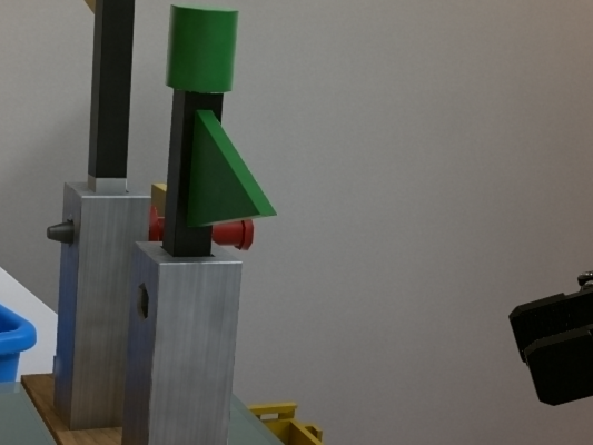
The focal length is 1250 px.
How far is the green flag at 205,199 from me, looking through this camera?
27 centimetres

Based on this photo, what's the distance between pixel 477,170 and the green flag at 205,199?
97 centimetres

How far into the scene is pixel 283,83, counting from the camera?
110 centimetres

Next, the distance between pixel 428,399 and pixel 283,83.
37 centimetres

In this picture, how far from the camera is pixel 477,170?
122 centimetres

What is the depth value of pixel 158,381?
28 centimetres

